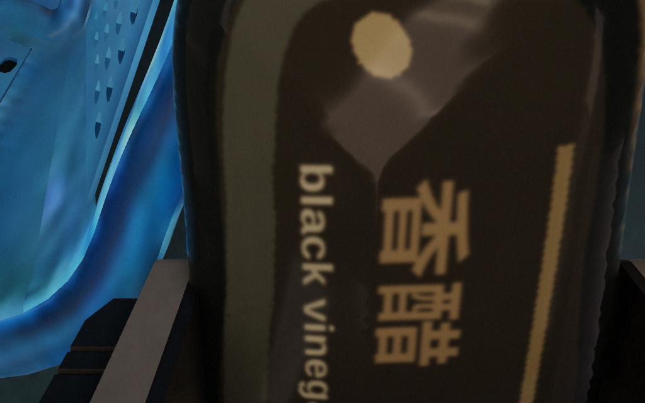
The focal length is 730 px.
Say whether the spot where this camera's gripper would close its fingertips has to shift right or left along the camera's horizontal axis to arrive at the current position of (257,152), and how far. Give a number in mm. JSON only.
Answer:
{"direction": "left", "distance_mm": 18}

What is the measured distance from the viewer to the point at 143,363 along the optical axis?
71 millimetres

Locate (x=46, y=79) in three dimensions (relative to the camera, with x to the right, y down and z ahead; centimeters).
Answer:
(-7.1, -3.2, 18.8)

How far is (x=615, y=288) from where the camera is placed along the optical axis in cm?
8.8

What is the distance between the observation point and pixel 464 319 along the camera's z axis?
0.253 ft

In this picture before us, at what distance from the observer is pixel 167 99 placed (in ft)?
0.358

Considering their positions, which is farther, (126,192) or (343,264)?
(126,192)

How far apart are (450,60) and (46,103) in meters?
0.138

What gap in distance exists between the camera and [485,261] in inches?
2.93

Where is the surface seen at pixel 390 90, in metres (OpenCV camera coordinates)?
(0.006, -0.010, 0.068)

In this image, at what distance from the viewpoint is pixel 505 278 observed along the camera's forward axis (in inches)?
2.96

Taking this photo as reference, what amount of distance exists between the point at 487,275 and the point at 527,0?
27 mm

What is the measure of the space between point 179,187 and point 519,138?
62mm

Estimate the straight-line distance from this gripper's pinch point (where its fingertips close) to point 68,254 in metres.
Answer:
0.067

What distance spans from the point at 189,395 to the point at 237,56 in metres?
0.036

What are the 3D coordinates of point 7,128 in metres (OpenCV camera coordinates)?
(-0.074, -0.017, 0.171)

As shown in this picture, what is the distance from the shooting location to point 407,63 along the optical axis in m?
0.068

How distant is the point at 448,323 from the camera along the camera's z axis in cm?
7.7

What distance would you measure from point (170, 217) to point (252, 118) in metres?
0.051

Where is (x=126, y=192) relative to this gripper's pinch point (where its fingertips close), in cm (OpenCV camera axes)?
(-4.2, -1.9, 2.1)

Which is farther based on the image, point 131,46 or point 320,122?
point 131,46

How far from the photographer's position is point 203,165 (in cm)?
7.6

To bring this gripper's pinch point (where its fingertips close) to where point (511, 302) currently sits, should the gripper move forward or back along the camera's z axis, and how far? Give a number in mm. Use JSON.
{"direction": "back", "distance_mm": 18}

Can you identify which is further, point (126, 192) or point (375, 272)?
point (126, 192)

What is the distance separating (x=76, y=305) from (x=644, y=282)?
0.089 meters
